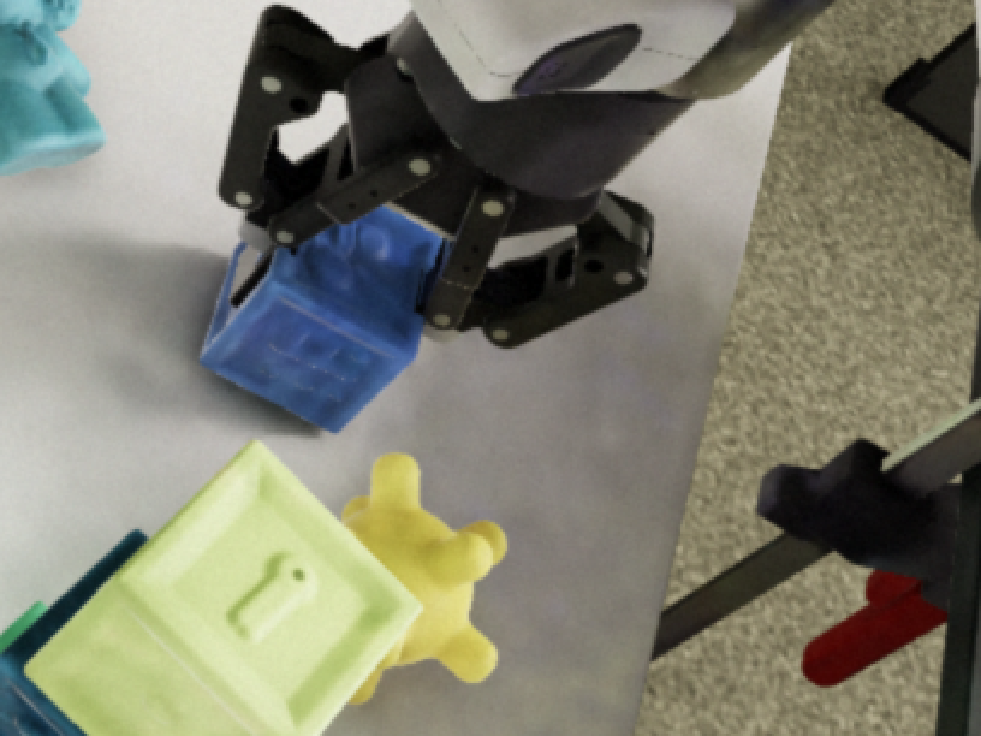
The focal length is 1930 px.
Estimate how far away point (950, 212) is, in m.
2.032
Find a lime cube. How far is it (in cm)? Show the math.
Pixel: (280, 612)
Endpoints: (137, 552), (319, 734)
Span in the image = √((319 − 137)² + (734 − 552)²) = 257 px
True span ≈ 5.4 cm
Distance = focal length × true span ÷ span in the image = 1930 × 5.4 ÷ 257 = 40.6 cm
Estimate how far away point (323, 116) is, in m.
0.714
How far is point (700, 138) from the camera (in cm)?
81.8
